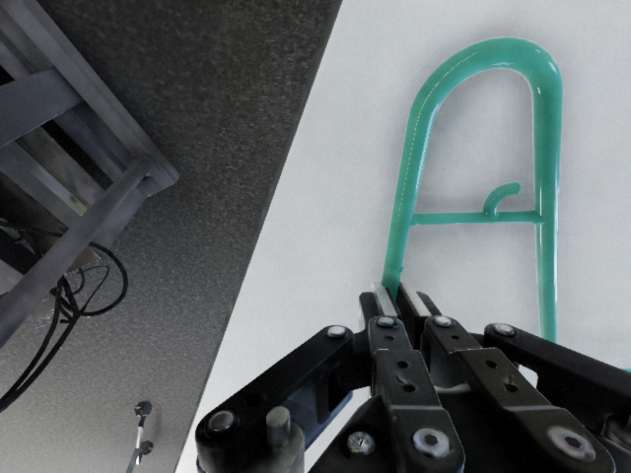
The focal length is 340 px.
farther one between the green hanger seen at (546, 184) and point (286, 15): Point (286, 15)
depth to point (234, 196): 101.6 centimetres
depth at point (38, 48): 71.4 centimetres
